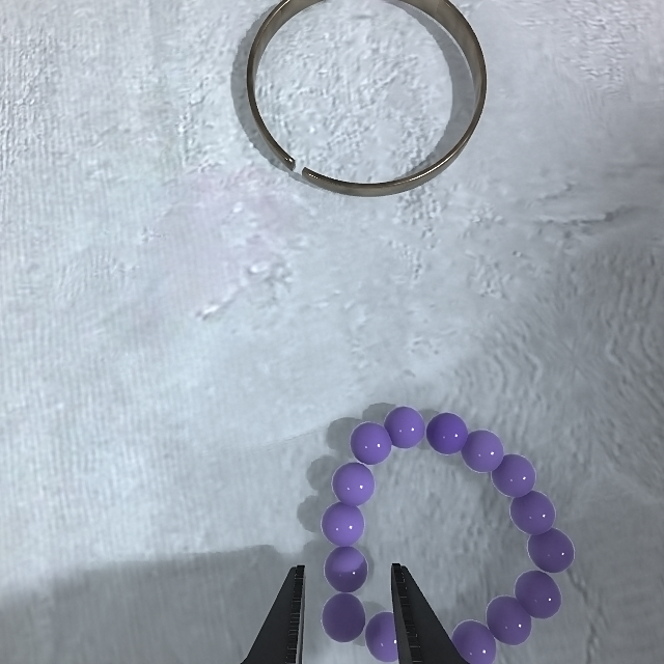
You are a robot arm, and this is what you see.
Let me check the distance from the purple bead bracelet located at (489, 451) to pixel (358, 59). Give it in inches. 4.4
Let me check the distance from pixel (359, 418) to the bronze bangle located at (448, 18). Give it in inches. 4.4
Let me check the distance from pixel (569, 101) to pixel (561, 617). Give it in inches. 5.4
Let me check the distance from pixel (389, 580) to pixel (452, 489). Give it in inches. 1.0
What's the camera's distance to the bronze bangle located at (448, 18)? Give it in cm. 14.3
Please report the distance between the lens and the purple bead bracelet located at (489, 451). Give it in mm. 117
